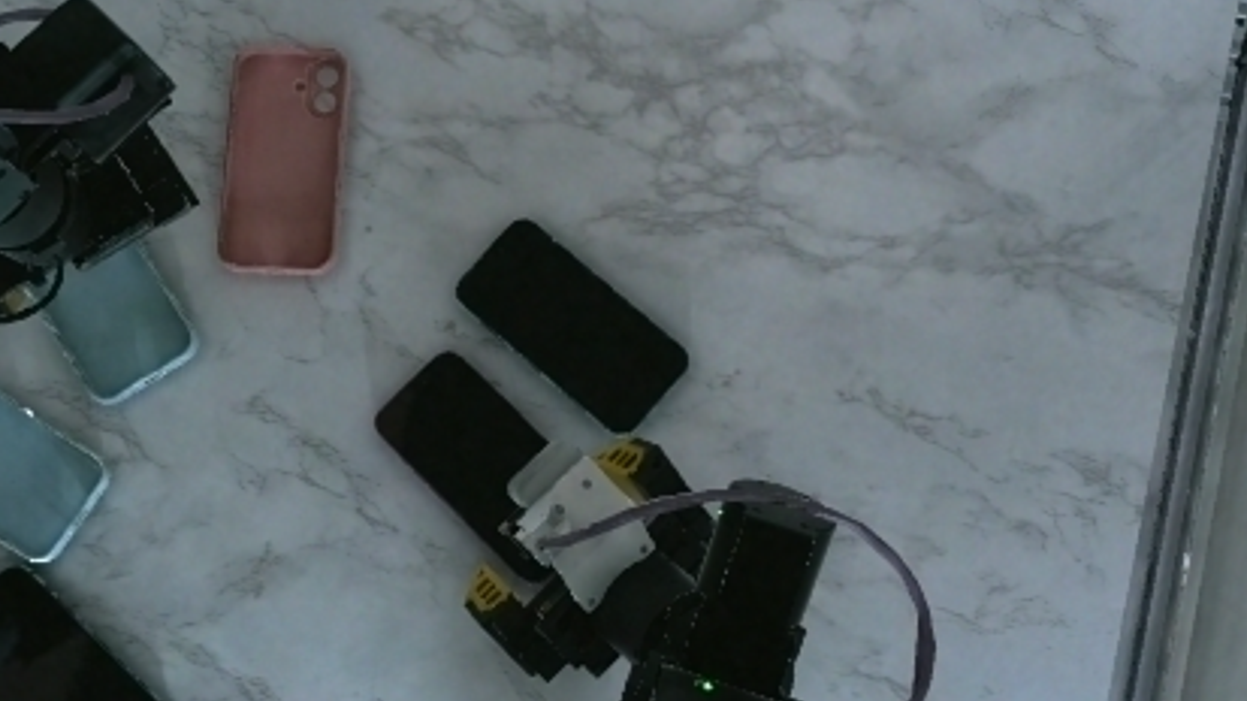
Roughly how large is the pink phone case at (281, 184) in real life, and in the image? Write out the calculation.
True size ≈ 15.6 cm
Opposite edges: (275, 274), (292, 45)
Size in pixels = sqrt((292 - 275)^2 + (274 - 45)^2) = 230 px
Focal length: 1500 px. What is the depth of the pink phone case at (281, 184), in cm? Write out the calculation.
Distance = focal length * true size / size in pixels = 1500 * 15.6 / 230 = 101.7 cm
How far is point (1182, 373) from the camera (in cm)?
102.0
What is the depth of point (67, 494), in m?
0.924
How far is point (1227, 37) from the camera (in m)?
1.002
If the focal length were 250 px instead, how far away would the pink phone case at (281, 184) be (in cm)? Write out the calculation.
Distance = focal length * true size / size in pixels = 250 * 15.6 / 230 = 17.0 cm
